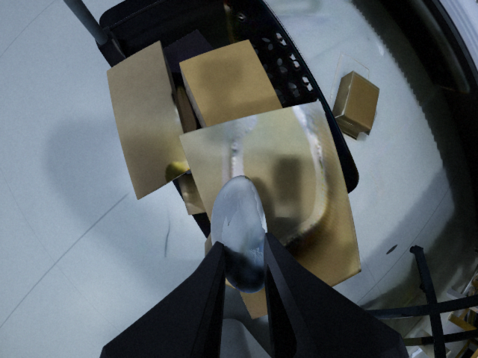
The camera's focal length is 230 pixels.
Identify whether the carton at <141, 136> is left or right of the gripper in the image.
left
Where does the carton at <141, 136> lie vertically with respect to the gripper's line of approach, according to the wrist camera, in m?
0.012 up
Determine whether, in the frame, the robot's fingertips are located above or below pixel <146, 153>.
below
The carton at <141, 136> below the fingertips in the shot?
no
